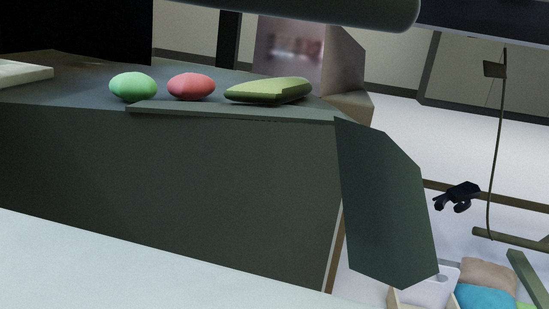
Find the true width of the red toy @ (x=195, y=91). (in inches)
I'd say 1.2 inches.
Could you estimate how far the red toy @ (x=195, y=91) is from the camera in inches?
Approximately 16.7 inches.
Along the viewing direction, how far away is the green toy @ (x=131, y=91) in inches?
It's 15.2 inches away.
